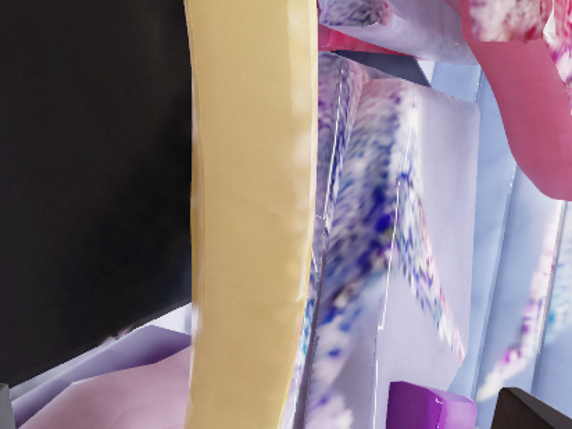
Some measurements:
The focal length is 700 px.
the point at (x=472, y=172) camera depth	75.8cm.
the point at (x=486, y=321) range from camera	81.9cm.
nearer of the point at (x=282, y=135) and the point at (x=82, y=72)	The point at (x=282, y=135).
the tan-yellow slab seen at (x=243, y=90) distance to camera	11.1cm.
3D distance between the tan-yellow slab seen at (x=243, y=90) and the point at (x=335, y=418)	34.4cm.
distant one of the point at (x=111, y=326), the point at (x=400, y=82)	The point at (x=400, y=82).
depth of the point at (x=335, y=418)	42.3cm.
